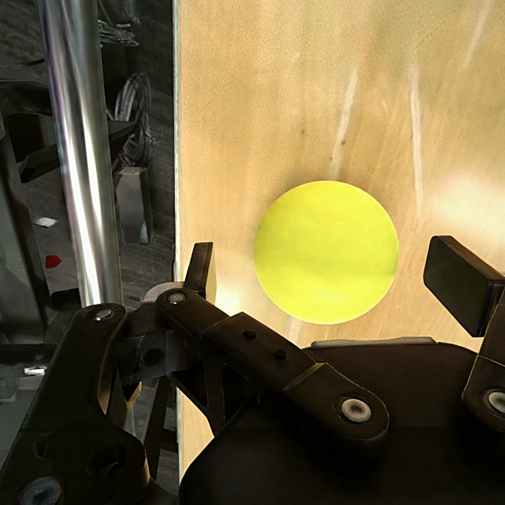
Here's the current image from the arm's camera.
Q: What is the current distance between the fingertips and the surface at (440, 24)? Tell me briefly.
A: About 10.1 centimeters from the surface at (440, 24).
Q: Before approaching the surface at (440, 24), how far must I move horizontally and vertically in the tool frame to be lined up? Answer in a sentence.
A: The sideways and vertical offset from the gripper's axis to the surface at (440, 24) is 4.9 centimeters to the right and 8.6 centimeters up.
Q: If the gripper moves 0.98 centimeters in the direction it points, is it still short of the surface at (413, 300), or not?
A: Yes.
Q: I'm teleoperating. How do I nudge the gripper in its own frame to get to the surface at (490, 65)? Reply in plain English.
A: 7.3 centimeters to the right, 7.1 centimeters up and 2.3 centimeters forward in the hand's frame.
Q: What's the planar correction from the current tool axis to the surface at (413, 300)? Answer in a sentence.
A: The sideways and vertical offset from the gripper's axis to the surface at (413, 300) is 6.3 centimeters to the right and 4.4 centimeters down.
